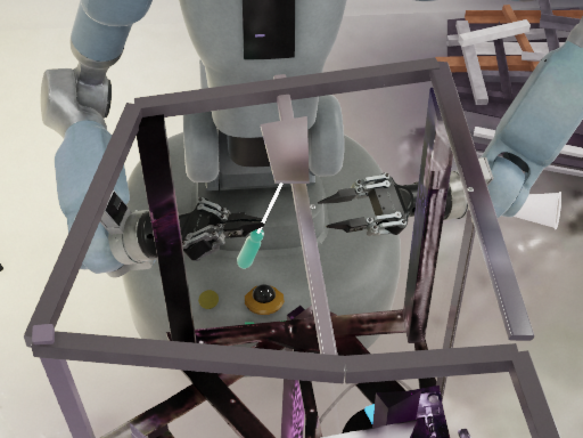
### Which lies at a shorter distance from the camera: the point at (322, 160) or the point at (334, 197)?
The point at (334, 197) sits closer.

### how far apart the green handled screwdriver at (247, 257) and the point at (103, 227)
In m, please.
Just about 0.23 m.

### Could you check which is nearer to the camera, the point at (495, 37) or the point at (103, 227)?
It's the point at (103, 227).

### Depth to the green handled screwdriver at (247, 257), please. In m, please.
Approximately 1.59 m.

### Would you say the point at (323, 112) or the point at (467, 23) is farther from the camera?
The farther one is the point at (467, 23).

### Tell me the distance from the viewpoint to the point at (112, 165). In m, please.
Its depth is about 1.19 m.

